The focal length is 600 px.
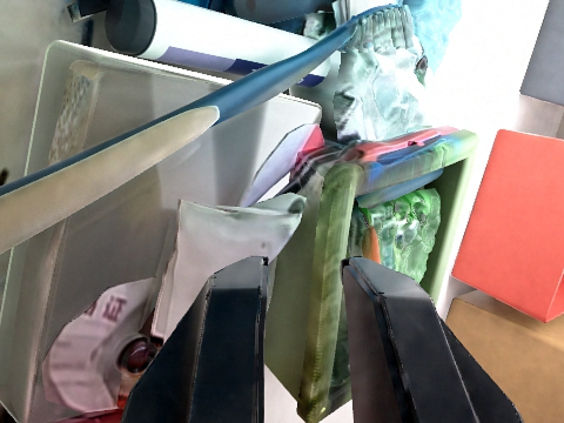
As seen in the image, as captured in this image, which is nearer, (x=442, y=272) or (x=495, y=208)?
(x=442, y=272)

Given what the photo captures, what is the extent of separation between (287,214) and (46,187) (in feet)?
0.292

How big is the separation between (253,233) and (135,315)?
4.6cm

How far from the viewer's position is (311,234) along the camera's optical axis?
214 millimetres

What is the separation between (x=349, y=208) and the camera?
20.4cm

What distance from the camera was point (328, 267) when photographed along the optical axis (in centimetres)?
20.5

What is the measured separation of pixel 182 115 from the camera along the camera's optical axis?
0.543ft

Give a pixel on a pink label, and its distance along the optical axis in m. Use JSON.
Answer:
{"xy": [121, 315], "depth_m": 0.185}

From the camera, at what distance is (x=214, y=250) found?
0.194m

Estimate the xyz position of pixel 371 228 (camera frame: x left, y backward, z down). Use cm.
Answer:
(-3.2, -21.7, 0.6)

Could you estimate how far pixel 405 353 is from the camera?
6.7 centimetres

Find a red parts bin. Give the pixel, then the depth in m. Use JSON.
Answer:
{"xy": [515, 235], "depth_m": 0.424}

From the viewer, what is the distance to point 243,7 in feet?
0.671

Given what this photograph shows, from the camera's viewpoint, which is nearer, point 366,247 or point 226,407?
point 226,407

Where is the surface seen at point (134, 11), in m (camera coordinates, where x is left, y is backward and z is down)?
(0.040, -0.164, -0.055)

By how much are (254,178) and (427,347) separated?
0.145 metres

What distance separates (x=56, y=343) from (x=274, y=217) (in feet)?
0.261

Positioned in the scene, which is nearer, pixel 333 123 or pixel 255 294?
pixel 255 294

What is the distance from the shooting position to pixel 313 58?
203mm
